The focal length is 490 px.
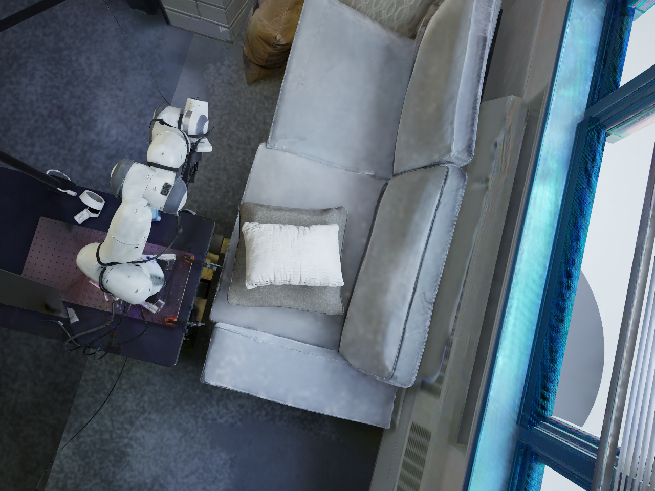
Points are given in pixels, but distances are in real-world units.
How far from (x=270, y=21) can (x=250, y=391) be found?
179.5 centimetres

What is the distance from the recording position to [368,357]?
2.032 m

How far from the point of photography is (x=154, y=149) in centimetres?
141.7

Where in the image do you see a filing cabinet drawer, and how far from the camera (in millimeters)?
(198,14), 2627 millimeters

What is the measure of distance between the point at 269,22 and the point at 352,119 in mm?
647

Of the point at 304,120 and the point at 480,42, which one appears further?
the point at 304,120

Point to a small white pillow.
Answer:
[265,264]

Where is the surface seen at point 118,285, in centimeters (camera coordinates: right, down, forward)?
(-64.5, 12.4, 151.1)

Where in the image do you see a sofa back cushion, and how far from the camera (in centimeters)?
[452,51], 209.2 centimeters

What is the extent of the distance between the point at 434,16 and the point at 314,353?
67.22 inches

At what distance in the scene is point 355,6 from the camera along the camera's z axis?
7.943 feet

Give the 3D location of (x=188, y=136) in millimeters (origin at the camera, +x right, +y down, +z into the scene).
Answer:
(-489, -383, 1718)

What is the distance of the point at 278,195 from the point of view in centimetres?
233.7

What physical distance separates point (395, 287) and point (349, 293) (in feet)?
1.238

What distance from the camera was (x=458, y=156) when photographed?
1.988 metres

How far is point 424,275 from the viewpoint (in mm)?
1942

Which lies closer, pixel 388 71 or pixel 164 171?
pixel 164 171

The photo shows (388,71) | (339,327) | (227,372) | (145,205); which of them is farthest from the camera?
(388,71)

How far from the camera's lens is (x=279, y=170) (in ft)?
7.729

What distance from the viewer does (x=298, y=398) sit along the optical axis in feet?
7.083

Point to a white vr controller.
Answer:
(96,206)
